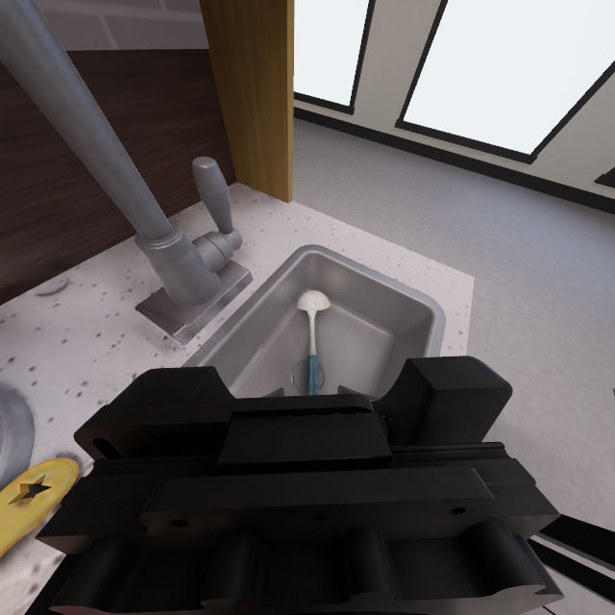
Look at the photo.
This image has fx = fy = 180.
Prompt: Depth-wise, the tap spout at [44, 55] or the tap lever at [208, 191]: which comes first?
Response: the tap spout

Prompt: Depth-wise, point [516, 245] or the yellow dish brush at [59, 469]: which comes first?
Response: the yellow dish brush at [59, 469]

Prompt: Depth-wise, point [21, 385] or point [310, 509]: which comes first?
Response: point [310, 509]

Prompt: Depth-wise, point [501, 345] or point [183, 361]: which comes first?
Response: point [183, 361]

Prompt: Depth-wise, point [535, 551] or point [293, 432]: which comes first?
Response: point [293, 432]

